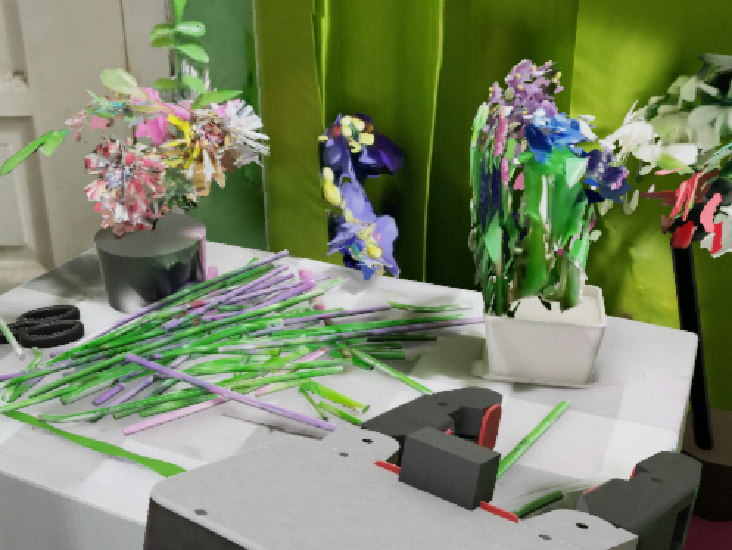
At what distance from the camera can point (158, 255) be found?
0.857m

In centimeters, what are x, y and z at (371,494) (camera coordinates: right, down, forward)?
(0.3, 10.1, 45.9)

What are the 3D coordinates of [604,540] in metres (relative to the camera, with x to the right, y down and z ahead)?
(0.108, 0.120, 0.458)

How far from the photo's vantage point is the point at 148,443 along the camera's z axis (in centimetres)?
71.4

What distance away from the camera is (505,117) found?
0.696m

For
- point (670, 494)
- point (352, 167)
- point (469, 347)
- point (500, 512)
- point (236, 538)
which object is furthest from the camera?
point (352, 167)

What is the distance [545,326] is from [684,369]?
0.422 ft

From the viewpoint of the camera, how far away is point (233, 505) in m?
0.424

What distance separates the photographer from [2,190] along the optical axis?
1.095 metres

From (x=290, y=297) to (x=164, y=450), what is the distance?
23.2 cm

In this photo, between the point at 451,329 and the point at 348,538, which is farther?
the point at 451,329

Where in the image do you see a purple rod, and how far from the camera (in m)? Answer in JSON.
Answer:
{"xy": [220, 279], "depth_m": 0.905}

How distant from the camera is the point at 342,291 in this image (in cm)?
92.6

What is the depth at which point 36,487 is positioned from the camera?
67.5cm

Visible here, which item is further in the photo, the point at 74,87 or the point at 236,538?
the point at 74,87

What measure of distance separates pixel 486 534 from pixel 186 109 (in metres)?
0.563

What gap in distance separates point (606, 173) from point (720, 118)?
0.211m

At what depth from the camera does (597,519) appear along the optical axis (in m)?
0.479

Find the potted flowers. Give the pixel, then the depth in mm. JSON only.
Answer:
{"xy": [139, 275], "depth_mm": 863}
